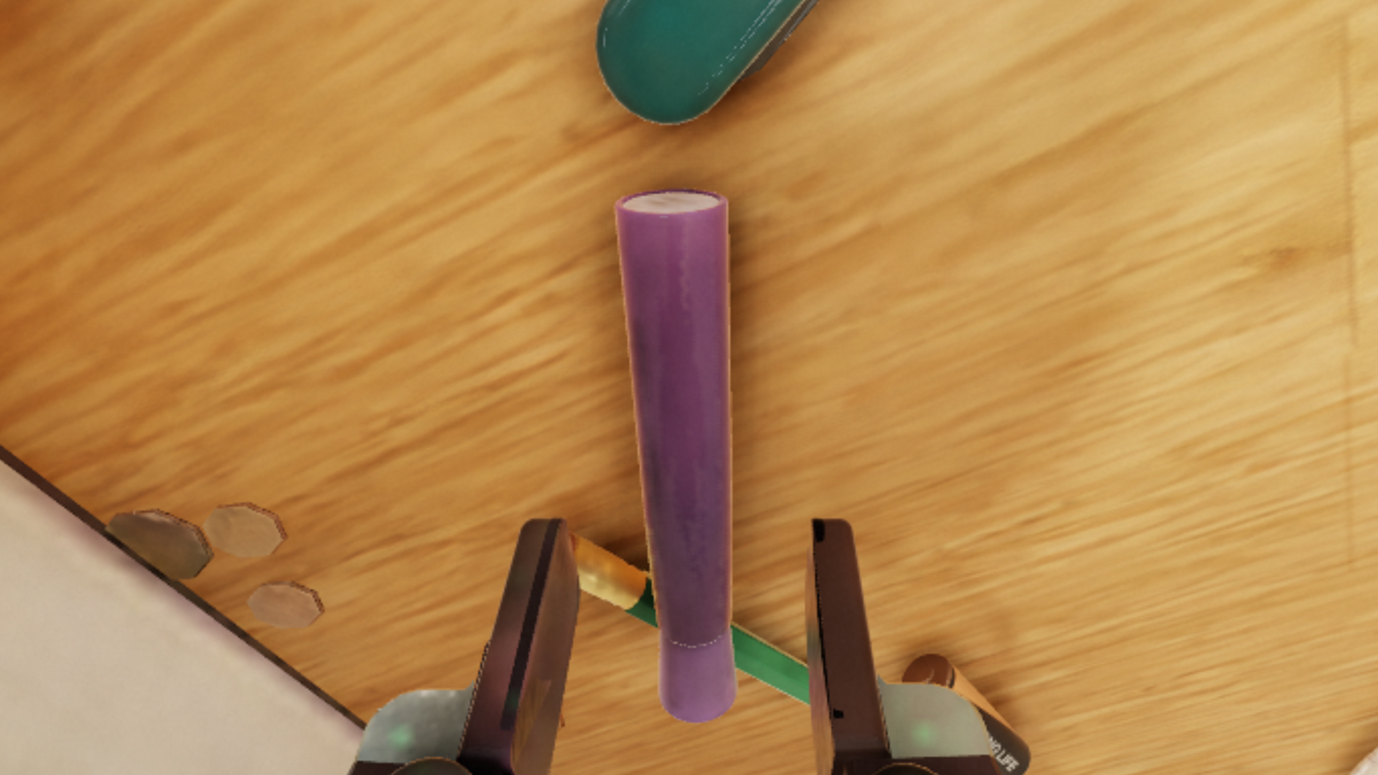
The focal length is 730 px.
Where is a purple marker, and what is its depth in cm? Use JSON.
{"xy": [689, 440], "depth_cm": 12.9}
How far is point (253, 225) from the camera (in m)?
0.129
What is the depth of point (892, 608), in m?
0.186
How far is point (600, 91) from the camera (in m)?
0.118
